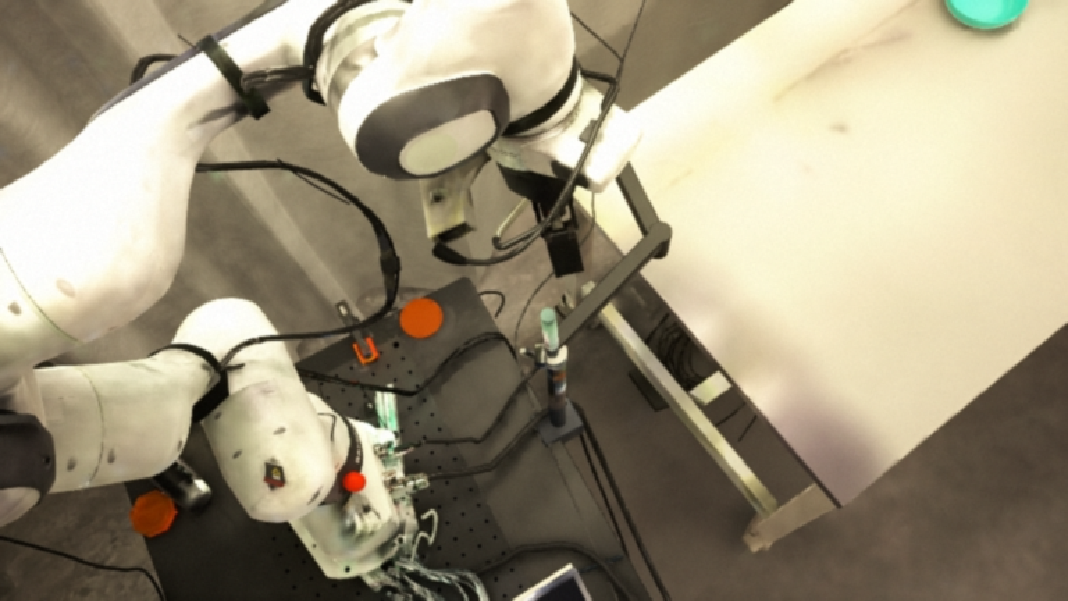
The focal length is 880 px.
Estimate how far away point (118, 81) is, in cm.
121.0
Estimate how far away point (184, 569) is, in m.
1.257
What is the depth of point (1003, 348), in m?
1.424
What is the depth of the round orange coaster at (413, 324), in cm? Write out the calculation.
True size: about 6.6 cm
Edges: (400, 317), (441, 317)
Apparent size = 441 - 400 = 41 px
Distance from the camera = focal length * true size / apparent size = 880 * 6.6 / 41 = 141.7 cm
